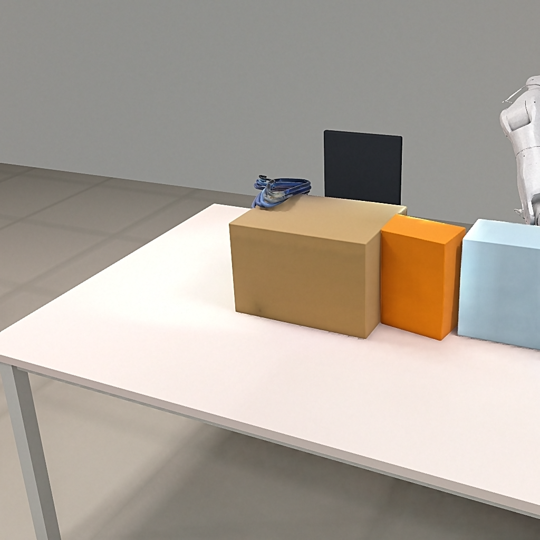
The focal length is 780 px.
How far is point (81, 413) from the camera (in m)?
3.119
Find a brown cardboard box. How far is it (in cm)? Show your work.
Position in the image: (280, 257)
Endpoints: (230, 240), (380, 271)
Span in the image = √((380 − 230)² + (271 − 240)²) = 153 px
Actual span ≈ 42.0 cm
Depth = focal length × actual span / span in the image = 780 × 42.0 / 153 = 214.1 cm
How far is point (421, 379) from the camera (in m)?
1.862
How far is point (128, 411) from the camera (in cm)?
311.8
